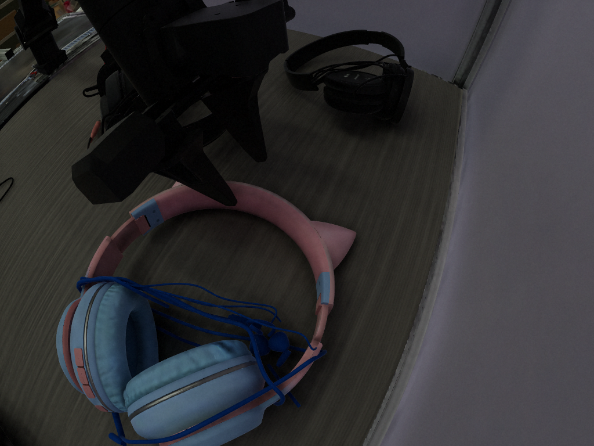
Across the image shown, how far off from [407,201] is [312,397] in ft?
0.644

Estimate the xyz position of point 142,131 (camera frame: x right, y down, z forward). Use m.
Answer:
(-0.074, -0.044, 0.121)

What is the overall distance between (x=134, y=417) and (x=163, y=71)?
18.6 centimetres

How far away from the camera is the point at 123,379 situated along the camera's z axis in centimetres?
12.4

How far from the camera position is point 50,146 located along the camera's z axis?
0.293 meters

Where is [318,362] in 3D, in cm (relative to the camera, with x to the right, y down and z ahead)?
(1.6, 10.3, 19.7)

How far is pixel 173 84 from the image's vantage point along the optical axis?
0.136 m

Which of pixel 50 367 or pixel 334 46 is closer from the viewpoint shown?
pixel 50 367

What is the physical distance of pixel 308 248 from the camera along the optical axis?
0.215 m

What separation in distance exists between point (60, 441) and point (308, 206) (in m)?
0.323

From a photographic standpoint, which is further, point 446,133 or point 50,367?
point 446,133

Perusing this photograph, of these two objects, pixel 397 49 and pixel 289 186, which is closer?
pixel 289 186

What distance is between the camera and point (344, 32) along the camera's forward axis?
1.137 ft

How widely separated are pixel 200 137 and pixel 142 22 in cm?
7.6

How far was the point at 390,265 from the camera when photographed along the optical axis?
237mm

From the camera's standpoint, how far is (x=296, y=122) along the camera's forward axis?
31.3cm

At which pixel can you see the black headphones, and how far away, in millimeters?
(398, 81), 267 millimeters

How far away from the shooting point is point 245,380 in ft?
0.441
